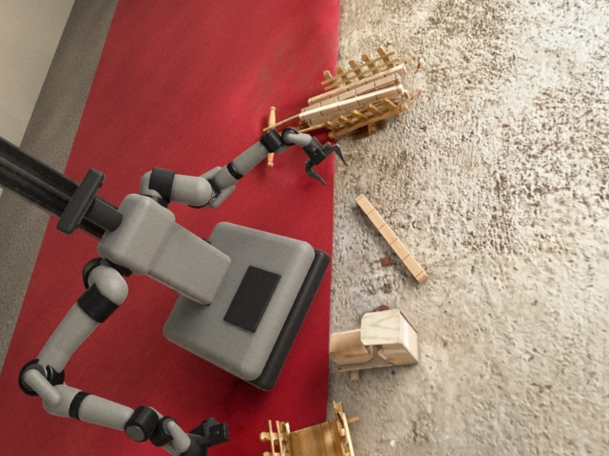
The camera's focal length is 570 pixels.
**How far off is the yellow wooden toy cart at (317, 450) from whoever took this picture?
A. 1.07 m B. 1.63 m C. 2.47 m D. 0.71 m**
B

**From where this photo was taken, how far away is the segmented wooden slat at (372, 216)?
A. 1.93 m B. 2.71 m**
A

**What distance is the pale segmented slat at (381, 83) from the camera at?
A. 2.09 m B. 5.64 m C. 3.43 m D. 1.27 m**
A

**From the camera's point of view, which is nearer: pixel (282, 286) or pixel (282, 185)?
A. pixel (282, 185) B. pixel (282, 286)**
B

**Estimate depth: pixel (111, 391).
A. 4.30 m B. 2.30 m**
B

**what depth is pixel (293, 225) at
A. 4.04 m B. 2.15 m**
B

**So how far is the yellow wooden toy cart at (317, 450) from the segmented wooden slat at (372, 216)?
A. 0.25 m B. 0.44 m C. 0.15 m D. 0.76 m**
D

